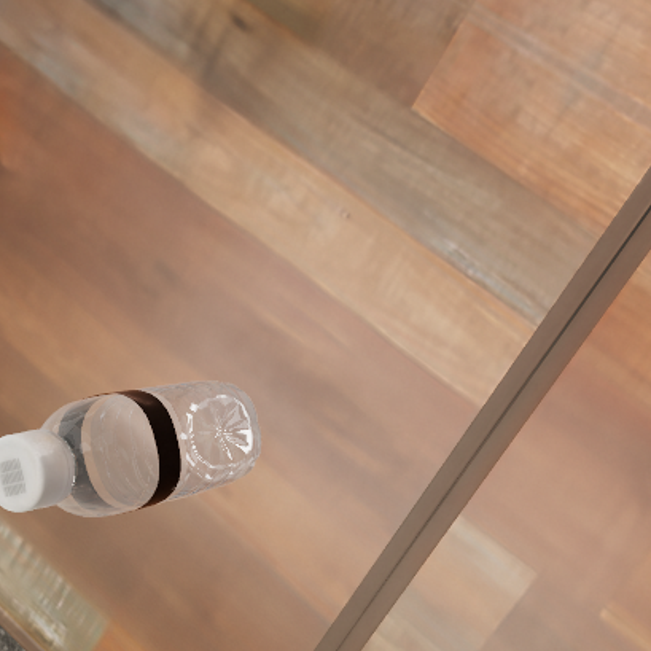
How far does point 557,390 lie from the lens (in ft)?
1.416

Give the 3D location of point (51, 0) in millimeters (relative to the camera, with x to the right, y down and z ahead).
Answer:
(-161, -190, 566)

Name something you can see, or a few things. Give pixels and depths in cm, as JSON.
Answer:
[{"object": "water bottle", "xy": [145, 425], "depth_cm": 41.6}]

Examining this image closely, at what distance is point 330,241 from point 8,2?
0.263 m

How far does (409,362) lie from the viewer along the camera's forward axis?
46.6 centimetres

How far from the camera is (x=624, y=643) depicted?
1.367 ft

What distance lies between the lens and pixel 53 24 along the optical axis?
0.566 m

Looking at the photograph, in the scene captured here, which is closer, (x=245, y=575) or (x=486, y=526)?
(x=486, y=526)

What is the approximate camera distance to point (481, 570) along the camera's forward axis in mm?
448

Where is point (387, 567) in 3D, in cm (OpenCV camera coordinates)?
(3.3, 12.9, 47.1)

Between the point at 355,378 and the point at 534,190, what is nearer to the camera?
the point at 534,190

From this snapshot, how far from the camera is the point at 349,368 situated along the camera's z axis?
48.1 centimetres

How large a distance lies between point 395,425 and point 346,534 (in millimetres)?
67

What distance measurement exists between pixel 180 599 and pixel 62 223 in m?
0.237

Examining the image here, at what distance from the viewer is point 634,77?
41.7cm

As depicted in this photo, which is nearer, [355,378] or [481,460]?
[481,460]

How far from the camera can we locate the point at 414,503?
0.465 metres

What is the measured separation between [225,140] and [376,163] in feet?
0.303
